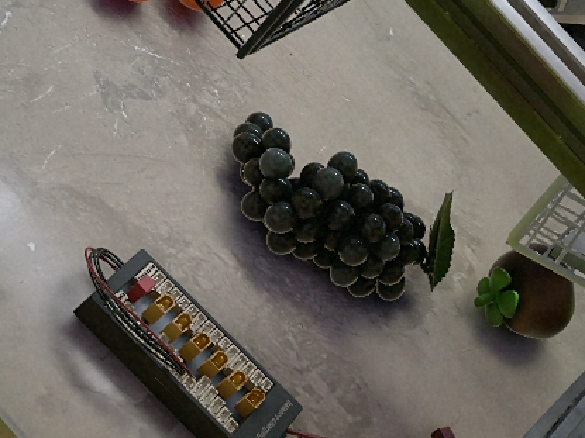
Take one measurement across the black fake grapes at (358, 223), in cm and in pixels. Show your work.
True span ≈ 15.4 cm
Endpoints: (239, 175), (451, 262)
Span in the image = √((451 − 239)² + (262 − 175)²) = 229 px
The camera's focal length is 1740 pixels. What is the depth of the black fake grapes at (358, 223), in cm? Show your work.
Depth = focal length × true span / span in the image = 1740 × 15.4 / 229 = 117.0 cm
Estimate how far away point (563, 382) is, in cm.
122.8
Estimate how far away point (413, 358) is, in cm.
114.7
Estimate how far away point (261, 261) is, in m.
1.114
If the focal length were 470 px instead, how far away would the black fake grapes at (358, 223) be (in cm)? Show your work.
Depth = focal length × true span / span in the image = 470 × 15.4 / 229 = 31.6 cm
